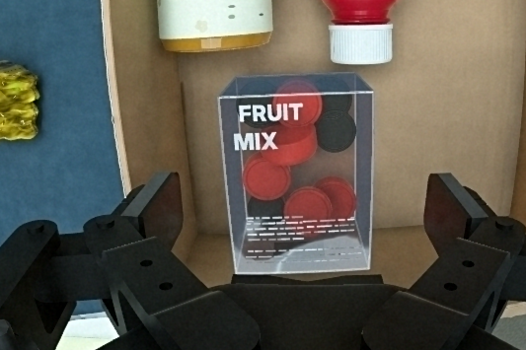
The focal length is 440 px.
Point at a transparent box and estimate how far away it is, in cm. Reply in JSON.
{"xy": [316, 225], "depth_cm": 24.1}
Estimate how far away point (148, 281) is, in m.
0.071
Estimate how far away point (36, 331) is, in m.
0.076
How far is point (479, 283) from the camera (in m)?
0.069
